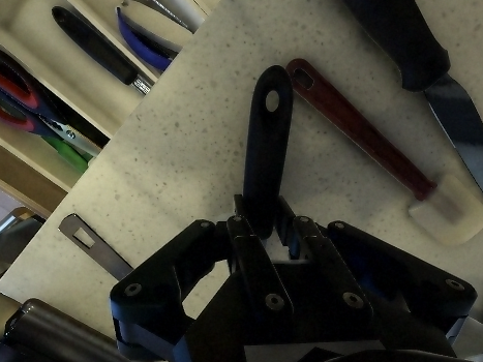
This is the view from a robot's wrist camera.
Please find the distance between the red handled scissors located at <50, 122> and the gripper's fingertips. Give it in centimetres. Just the number.

29.7

How far must the arm move sideways so the gripper is aligned with the red handled small spatula located at <446, 209>? Give it in centimetres.

right by 17.1

What's the distance from the claw tips to the black handled utensil located at <422, 65>? Give it in centimetres. Just the number.

15.2

I'd like the distance from the camera to the red handled small spatula located at <446, 209>. Give it in centimetres. Just the number.

19.2

